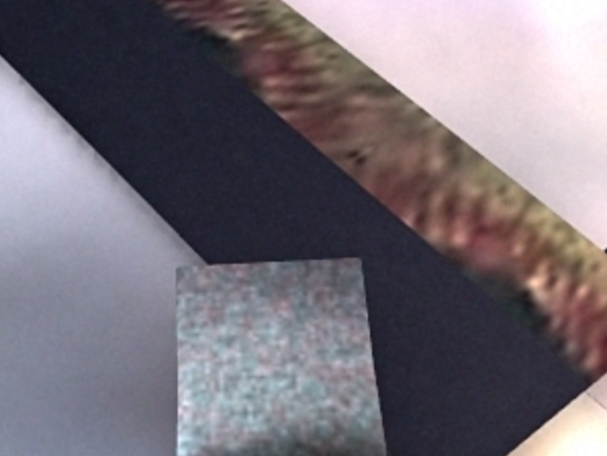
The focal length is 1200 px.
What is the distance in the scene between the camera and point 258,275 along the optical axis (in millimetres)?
169

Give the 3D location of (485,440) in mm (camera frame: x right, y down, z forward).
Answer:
(33, 39, 219)

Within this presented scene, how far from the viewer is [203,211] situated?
0.853 feet

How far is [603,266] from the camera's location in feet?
0.80

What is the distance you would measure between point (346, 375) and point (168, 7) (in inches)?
6.65

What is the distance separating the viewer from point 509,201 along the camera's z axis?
257 millimetres

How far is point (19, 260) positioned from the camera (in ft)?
0.84

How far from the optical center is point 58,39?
299mm

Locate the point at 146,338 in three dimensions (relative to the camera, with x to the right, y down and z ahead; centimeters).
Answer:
(-3.2, 2.2, 24.2)

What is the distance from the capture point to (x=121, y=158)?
27.2 cm

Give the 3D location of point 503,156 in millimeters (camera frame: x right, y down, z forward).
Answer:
(45, -16, 269)

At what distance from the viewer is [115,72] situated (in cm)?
29.0

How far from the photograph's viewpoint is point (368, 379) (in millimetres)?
159
